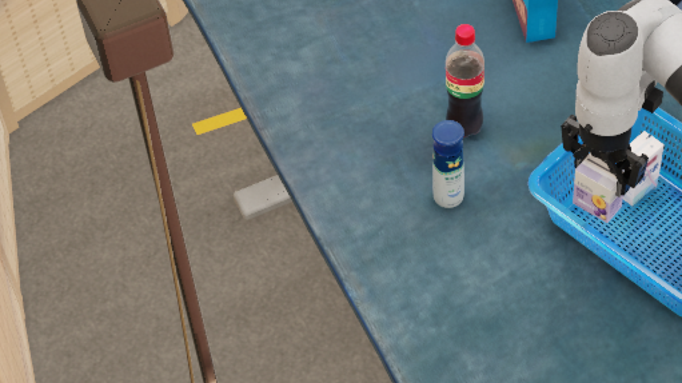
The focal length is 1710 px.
Of the blue snack box @ (x=538, y=15) and the surface at (x=22, y=28), the shallower in depth is the blue snack box @ (x=538, y=15).
The z-distance from the camera to the soda bottle @ (x=463, y=90) is 9 feet.
Measured from the camera, the blue basket @ (x=541, y=179) is 9 feet away.
The camera sees the surface at (x=319, y=94) at a depth of 10 feet.
The vector from the surface at (x=438, y=106) to the blue basket @ (x=541, y=179) has a length of 1 foot.
In the real scene, the surface at (x=319, y=94) and the soda bottle @ (x=463, y=90) are separated by 1 foot, point to point.
Measured point to point, the surface at (x=228, y=79) and the blue snack box @ (x=538, y=15) are 2 feet apart.
Straight-line distance, the surface at (x=370, y=154) to the surface at (x=22, y=28): 4 feet.
